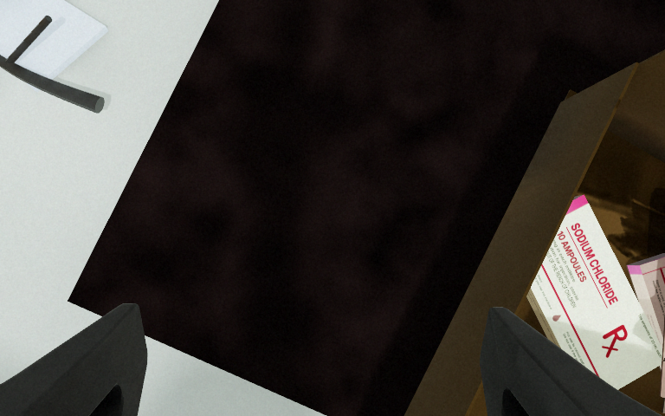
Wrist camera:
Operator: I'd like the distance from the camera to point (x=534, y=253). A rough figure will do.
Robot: Somewhere near 23 inches.
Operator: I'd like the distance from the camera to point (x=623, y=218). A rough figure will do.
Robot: Somewhere near 29 inches.
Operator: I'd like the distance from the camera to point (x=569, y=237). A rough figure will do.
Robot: Somewhere near 28 inches.
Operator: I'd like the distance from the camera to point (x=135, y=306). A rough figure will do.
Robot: Somewhere near 4 inches.
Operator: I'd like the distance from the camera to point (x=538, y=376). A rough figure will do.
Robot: Somewhere near 3 inches.
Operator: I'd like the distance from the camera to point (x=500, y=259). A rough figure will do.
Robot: Somewhere near 26 inches.
